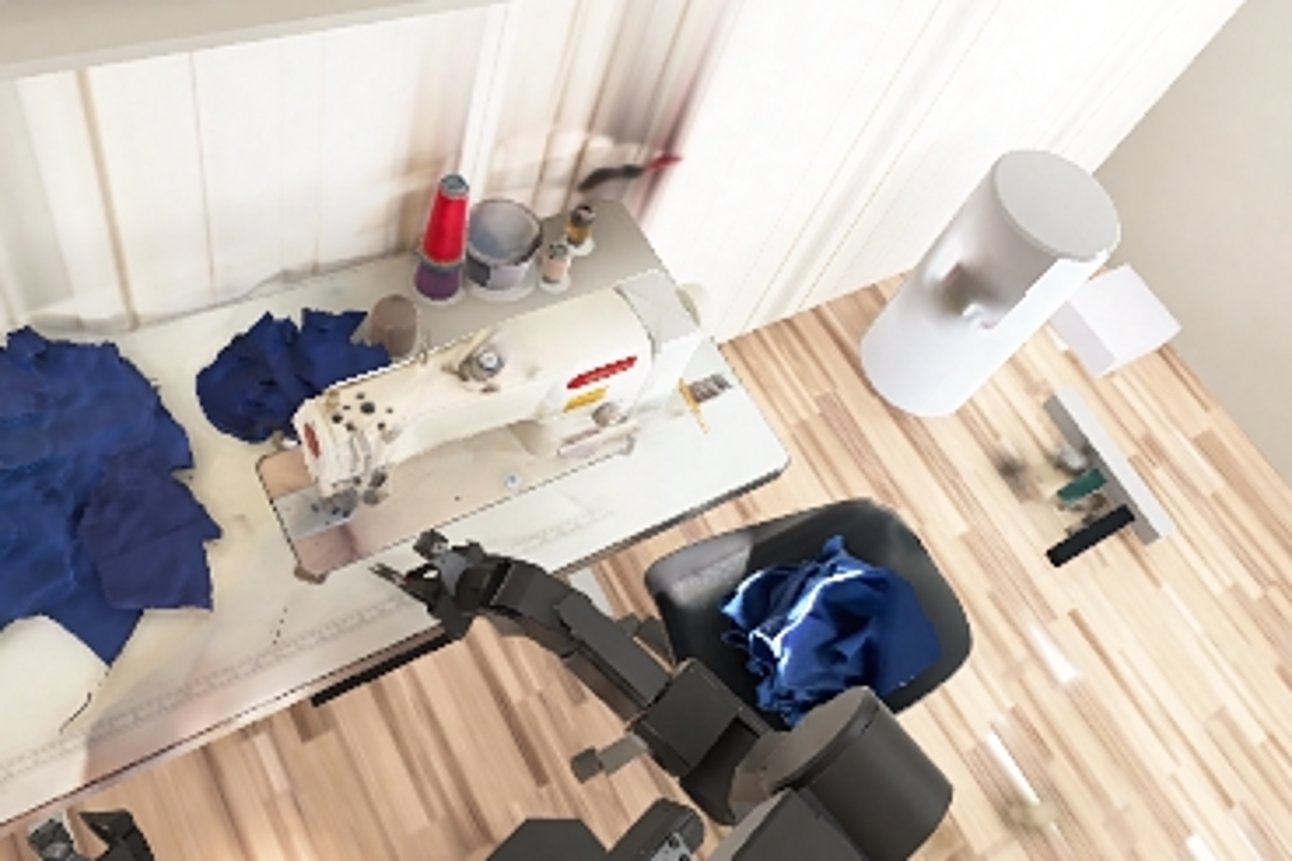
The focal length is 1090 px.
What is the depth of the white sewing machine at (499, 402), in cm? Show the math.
Actual span ≈ 59.3 cm
Edges: (269, 498), (696, 322)
Span in the image = √((696 - 269)² + (498 - 322)²) = 462 px
Depth = focal length · actual span / span in the image = 1090 · 59.3 / 462 = 139.9 cm
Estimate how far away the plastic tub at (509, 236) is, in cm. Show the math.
Actual span ≈ 13.5 cm
Edges: (499, 289), (506, 199)
Span in the image = √((506 - 499)² + (289 - 199)²) = 90 px
Depth = focal length · actual span / span in the image = 1090 · 13.5 / 90 = 163.5 cm
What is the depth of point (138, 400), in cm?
135.8
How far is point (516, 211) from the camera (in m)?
1.63
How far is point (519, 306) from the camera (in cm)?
165.1
